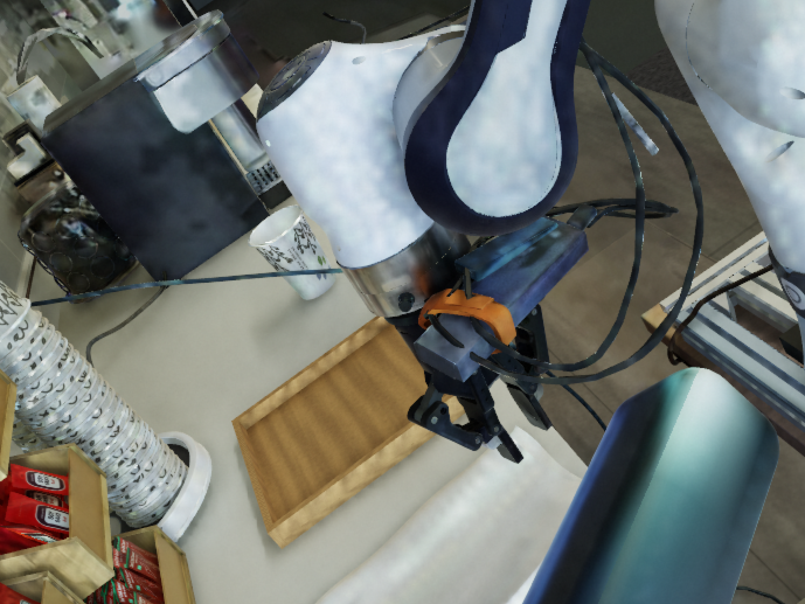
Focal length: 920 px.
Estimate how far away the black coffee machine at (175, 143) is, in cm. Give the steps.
Physical size: about 35.7 cm
Edge pixels: (122, 64), (238, 238)
Apparent size = sqrt((238 - 122)^2 + (238 - 64)^2) = 209 px
Depth = focal length * physical size / apparent size = 920 * 35.7 / 209 = 157.1 cm
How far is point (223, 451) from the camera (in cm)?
110.1
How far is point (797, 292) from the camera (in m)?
0.75
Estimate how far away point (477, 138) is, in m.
0.50
